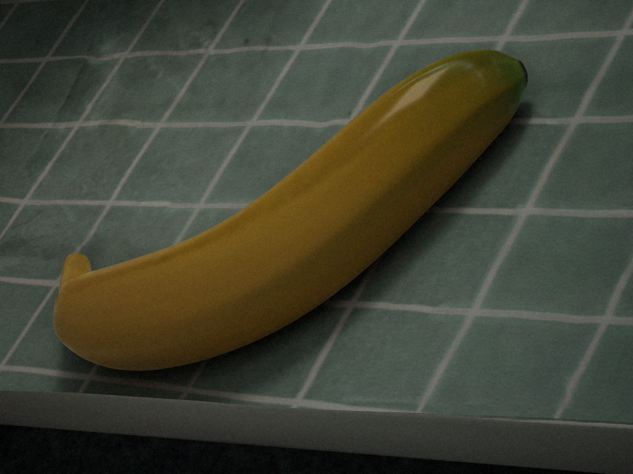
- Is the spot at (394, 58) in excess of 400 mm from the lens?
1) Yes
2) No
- 1
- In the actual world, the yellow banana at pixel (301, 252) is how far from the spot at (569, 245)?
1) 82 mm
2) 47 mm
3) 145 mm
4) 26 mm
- 1
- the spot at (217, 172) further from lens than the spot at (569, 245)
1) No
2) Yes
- 2
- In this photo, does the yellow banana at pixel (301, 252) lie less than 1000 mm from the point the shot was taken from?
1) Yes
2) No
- 1
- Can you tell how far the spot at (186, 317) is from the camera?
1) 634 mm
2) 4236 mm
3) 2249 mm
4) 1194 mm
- 1
